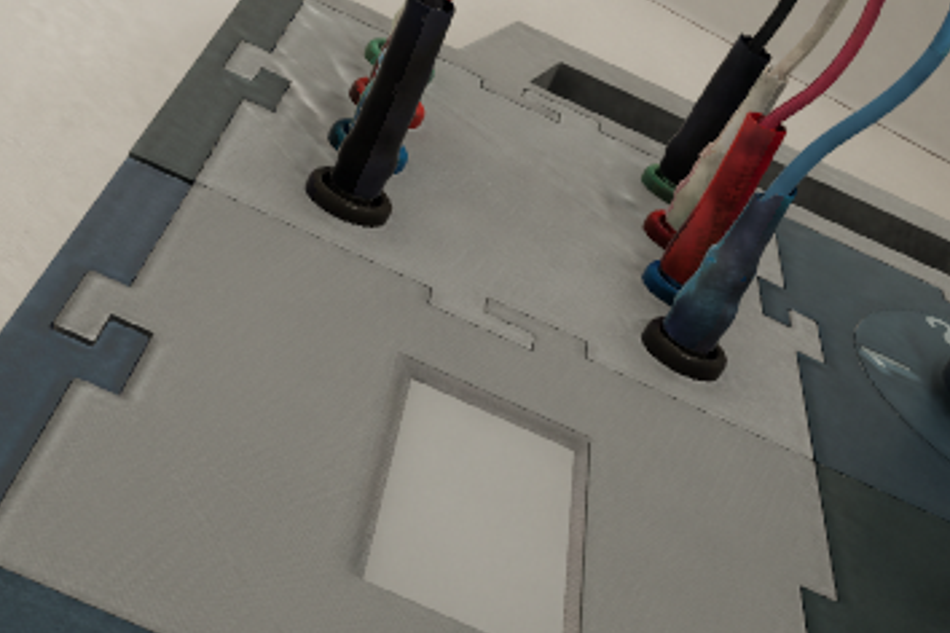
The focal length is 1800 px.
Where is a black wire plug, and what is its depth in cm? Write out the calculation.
Pixel: (395, 100)
Opposite edges: (350, 195), (434, 8)
Span in the image = sqrt((434 - 350)^2 + (195 - 8)^2) = 205 px
True span: about 3.1 cm
Distance from the camera = focal length * true span / span in the image = 1800 * 3.1 / 205 = 27.2 cm
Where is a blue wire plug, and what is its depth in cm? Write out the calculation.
Pixel: (728, 266)
Opposite edges: (681, 343), (780, 194)
Span in the image = sqrt((780 - 681)^2 + (343 - 194)^2) = 179 px
True span: about 2.7 cm
Distance from the camera = focal length * true span / span in the image = 1800 * 2.7 / 179 = 27.2 cm
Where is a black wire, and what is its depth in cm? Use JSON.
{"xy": [760, 36], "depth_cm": 32.1}
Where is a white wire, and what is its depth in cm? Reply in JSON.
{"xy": [835, 4], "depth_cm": 29.4}
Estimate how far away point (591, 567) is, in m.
0.22
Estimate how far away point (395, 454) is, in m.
0.22
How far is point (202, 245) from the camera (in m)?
0.24
